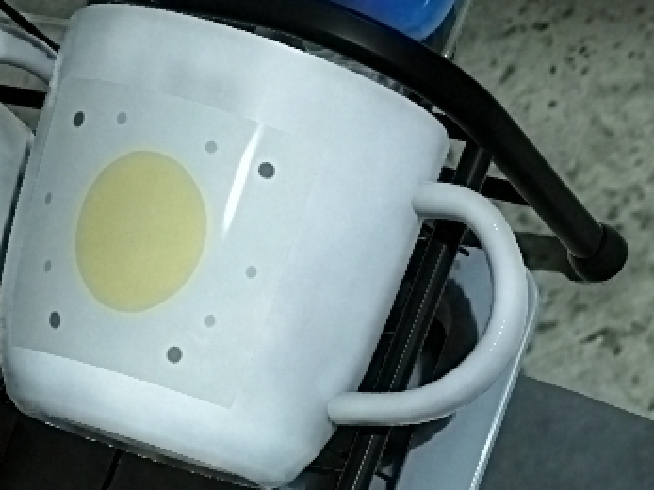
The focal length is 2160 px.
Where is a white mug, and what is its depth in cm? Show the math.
Position in the image: (178, 313)
Edge pixels: (19, 194), (521, 338)
Apparent size = √((521 − 19)² + (338 − 194)²) = 522 px
Physical size ≈ 12.9 cm
Distance from the camera = focal length × physical size ÷ apparent size = 2160 × 12.9 ÷ 522 = 53.4 cm
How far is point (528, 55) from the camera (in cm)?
66.3
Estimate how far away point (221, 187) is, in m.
0.509
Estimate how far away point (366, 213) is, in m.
0.525
